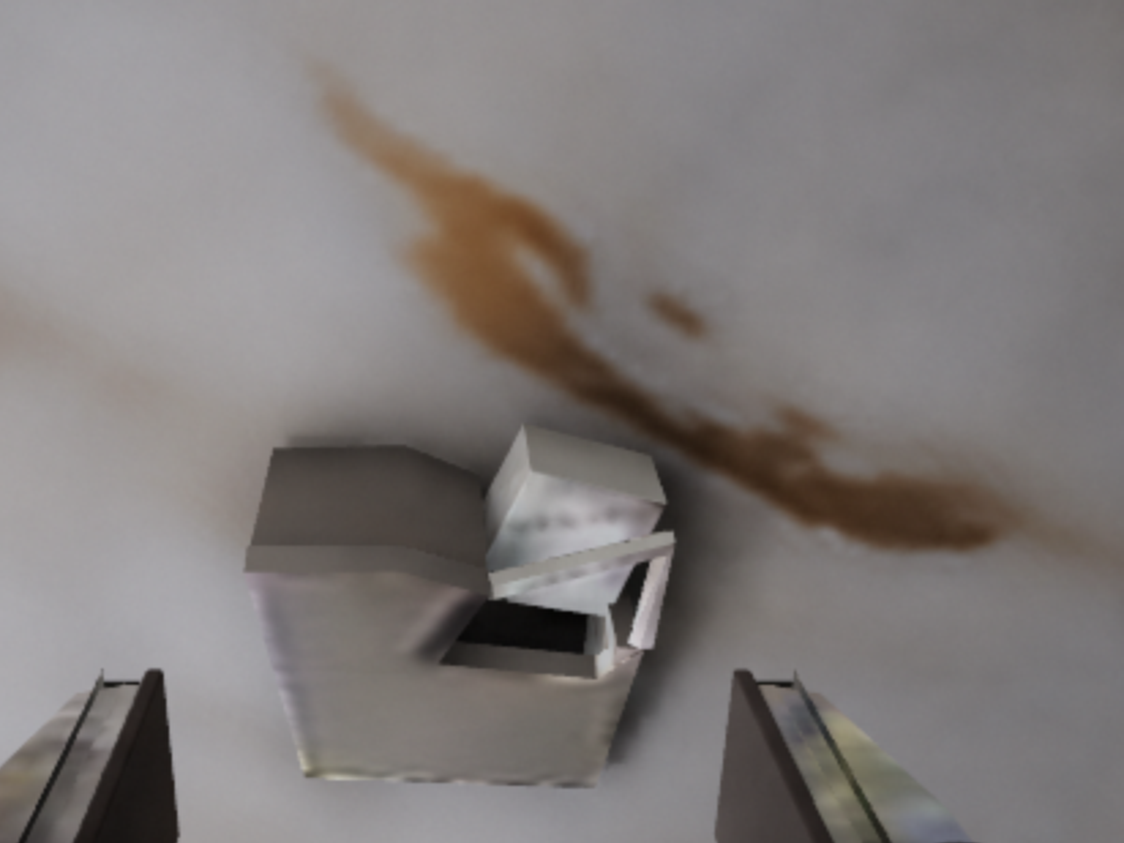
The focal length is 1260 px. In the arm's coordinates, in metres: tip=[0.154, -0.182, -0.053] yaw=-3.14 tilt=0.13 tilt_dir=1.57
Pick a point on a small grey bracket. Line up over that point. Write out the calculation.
Small grey bracket: at (386, 686)
Going straight down, the gripper lands at: (443, 603)
Offset right in the image ≈ -0.008 m
Offset up in the image ≈ -0.019 m
Image right, in the arm's axes = (cos(yaw), sin(yaw)) = (cos(-3.14), sin(-3.14)) = (-1.000, -0.002)
Image up, in the arm's axes = (-sin(yaw), cos(yaw)) = (0.002, -1.000)
Move = offset right * image right + offset up * image up = -0.008 * (-1.000, -0.002) + (-0.019) * (0.002, -1.000) = (0.008, 0.019) m
Goal = tip + move = (0.154, -0.182) + (0.008, 0.019) = (0.162, -0.163) m
Distance to move = sqrt(0.008^2 + 0.019^2) = 0.021 m
Lined up before the move (within 0.02 m)? 0.021 >= 0.02, so no
